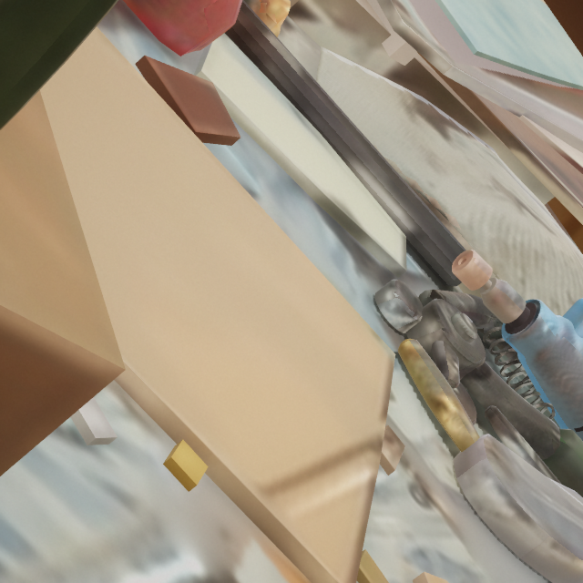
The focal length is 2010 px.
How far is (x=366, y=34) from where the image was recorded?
759 mm

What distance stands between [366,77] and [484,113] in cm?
5.2

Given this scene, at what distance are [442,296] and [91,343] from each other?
0.359 m

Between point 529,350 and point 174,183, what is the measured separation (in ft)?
0.501

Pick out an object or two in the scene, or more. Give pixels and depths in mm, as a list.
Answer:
- white tile strip (268,111): 654 mm

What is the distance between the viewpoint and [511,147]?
768 mm

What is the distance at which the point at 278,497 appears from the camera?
47.6cm

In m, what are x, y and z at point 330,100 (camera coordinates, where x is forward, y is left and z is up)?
(0.681, -0.013, 0.065)

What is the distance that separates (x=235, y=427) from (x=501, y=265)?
0.235 metres

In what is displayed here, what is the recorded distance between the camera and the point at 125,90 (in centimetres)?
56.7

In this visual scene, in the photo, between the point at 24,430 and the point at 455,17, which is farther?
the point at 455,17

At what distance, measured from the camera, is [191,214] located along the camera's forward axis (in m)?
0.546

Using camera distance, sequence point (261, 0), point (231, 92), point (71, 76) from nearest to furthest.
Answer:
point (71, 76), point (231, 92), point (261, 0)

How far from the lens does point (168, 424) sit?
46.5 centimetres

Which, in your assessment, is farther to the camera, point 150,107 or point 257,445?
point 150,107

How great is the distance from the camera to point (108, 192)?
1.685 feet

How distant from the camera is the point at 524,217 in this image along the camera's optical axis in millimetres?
721

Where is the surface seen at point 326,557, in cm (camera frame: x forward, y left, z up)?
(47.5, -0.8, -6.3)
